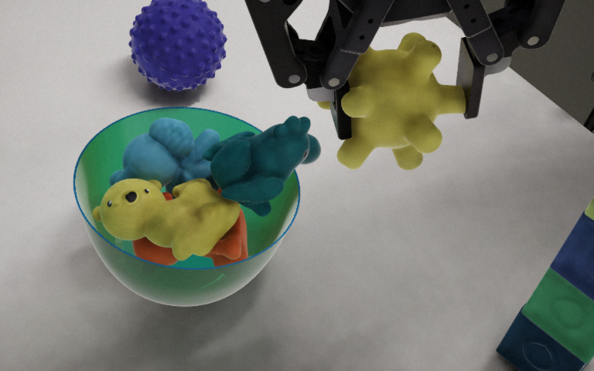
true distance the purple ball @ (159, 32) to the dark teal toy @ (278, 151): 0.199m
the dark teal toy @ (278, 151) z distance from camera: 0.533m
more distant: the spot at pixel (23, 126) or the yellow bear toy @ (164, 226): the spot at pixel (23, 126)
